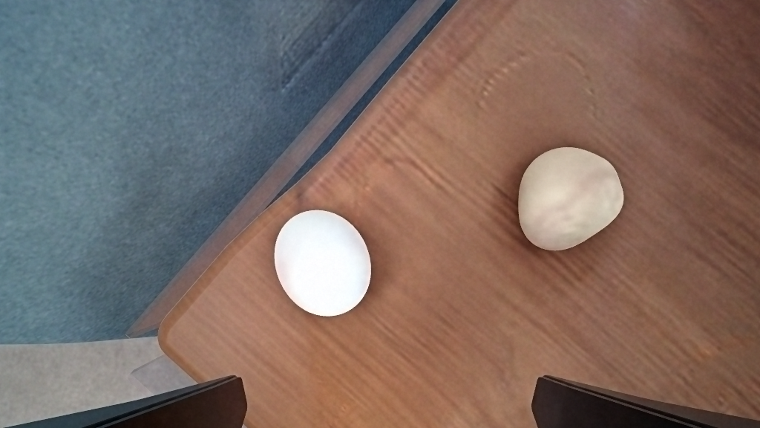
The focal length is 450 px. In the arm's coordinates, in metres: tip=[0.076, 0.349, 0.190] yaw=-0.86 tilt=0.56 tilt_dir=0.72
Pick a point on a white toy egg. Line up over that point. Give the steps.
White toy egg: pixel (331, 258)
Spot straight below the gripper: (386, 313)
Gap right in the image: about -0.023 m
Gap up in the image: about 0.029 m
Image right, in the arm's axes = (cos(yaw), sin(yaw)) = (cos(-0.86), sin(-0.86)) = (0.652, -0.758)
Image up, in the arm's axes = (-sin(yaw), cos(yaw)) = (0.758, 0.652)
Move = gap right * image right + gap up * image up = -0.023 * (0.652, -0.758) + 0.029 * (0.758, 0.652) = (0.007, 0.036) m
Goal = tip + move = (0.076, 0.349) + (0.007, 0.036) = (0.083, 0.385) m
Distance to move = sqrt(0.007^2 + 0.036^2) = 0.037 m
Lined up to begin with (within 0.02 m)? 0.037 >= 0.02, so no
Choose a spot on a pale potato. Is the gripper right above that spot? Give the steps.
Pale potato: pixel (591, 191)
Spot straight below the gripper: (386, 313)
Gap right in the image: about 0.091 m
Gap up in the image: about 0.059 m
Image right, in the arm's axes = (cos(yaw), sin(yaw)) = (cos(-0.86), sin(-0.86)) = (0.652, -0.758)
Image up, in the arm's axes = (-sin(yaw), cos(yaw)) = (0.758, 0.652)
Move = gap right * image right + gap up * image up = 0.091 * (0.652, -0.758) + 0.059 * (0.758, 0.652) = (0.104, -0.031) m
Goal = tip + move = (0.076, 0.349) + (0.104, -0.031) = (0.180, 0.318) m
Distance to move = sqrt(0.104^2 + (-0.031)^2) = 0.109 m
Lined up (within 0.02 m)? 0.109 >= 0.02, so no
